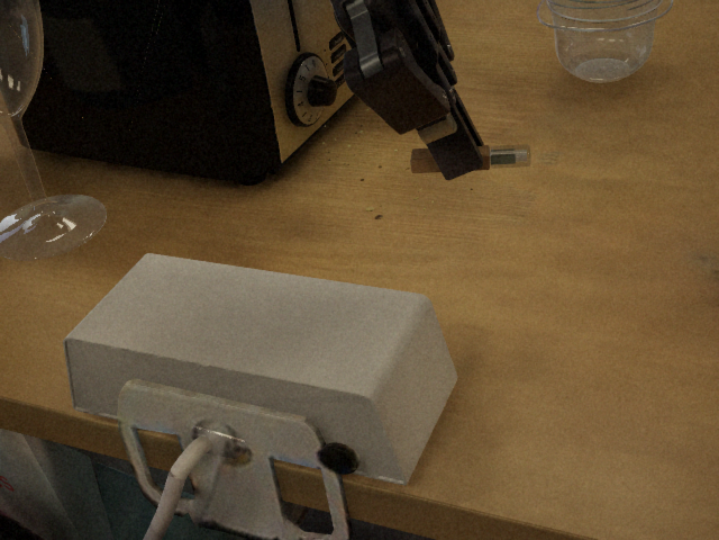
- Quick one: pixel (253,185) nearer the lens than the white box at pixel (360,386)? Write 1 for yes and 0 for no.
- 0
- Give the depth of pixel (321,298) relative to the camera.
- Roughly 49.6 centimetres.
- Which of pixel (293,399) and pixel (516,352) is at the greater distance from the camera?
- Pixel (516,352).
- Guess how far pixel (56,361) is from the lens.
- Roughly 57.5 centimetres.
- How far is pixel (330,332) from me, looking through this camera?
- Roughly 47.3 centimetres.
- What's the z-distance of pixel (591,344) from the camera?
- Roughly 52.8 centimetres.
